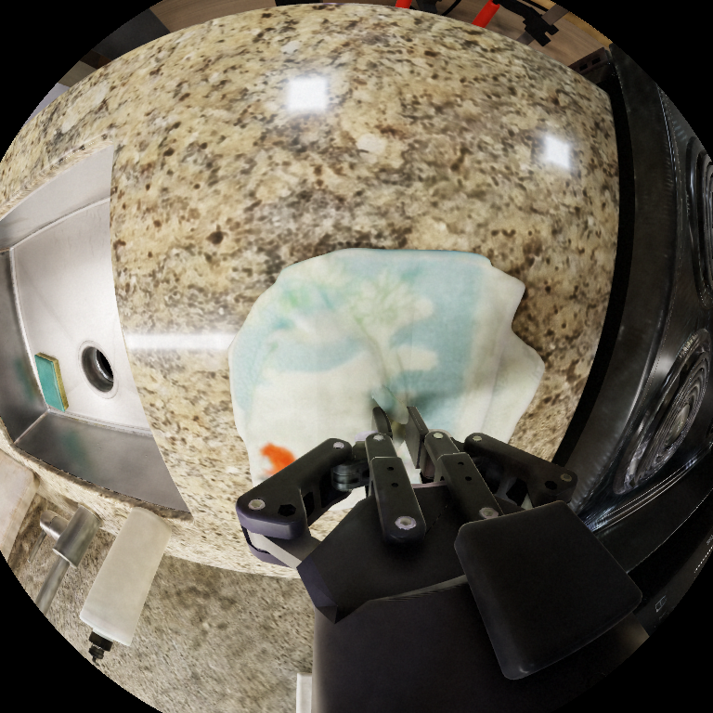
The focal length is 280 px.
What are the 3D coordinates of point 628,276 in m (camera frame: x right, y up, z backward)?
(0.226, 0.067, -0.147)

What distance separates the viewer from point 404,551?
6.3 cm

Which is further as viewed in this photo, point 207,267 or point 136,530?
point 136,530

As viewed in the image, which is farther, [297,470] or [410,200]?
[410,200]

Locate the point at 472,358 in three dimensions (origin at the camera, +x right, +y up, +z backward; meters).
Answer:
(0.073, -0.001, -0.167)

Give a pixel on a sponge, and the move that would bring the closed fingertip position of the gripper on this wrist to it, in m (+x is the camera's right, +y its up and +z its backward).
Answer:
[58, 398], offset (-0.632, -0.047, -0.163)

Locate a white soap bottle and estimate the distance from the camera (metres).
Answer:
(149,534), 0.216 metres

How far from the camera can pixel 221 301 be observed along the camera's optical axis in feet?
0.514

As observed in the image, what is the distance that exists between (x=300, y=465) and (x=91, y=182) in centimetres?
35.6

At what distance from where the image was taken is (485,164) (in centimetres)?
13.0

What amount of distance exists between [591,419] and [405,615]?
0.871ft

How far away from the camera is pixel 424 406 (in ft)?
0.589

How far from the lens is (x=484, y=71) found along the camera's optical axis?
10.1cm

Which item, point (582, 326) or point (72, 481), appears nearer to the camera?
point (582, 326)

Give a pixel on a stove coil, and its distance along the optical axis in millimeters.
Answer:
[658,441], 158 millimeters

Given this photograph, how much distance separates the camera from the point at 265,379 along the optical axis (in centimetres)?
14.9

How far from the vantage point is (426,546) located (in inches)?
2.53

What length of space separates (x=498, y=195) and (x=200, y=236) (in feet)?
0.605

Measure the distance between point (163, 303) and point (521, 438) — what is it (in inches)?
11.97

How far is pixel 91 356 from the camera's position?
0.356 metres
